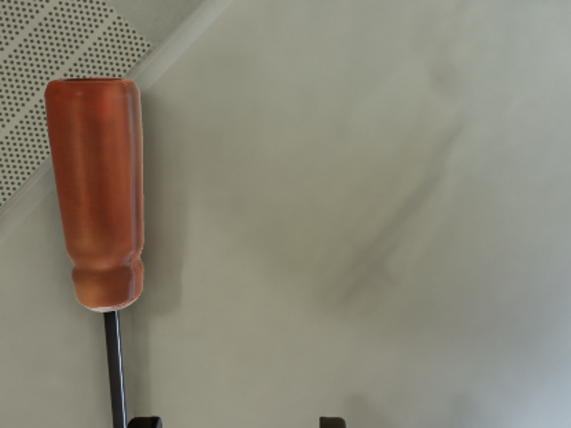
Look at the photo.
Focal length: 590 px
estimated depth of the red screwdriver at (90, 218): 21.0 centimeters
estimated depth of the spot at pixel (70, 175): 20.6 centimeters
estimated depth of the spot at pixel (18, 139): 38.7 centimeters
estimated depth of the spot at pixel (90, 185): 20.6 centimeters
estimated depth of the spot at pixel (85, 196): 20.7 centimeters
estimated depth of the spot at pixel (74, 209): 21.0 centimeters
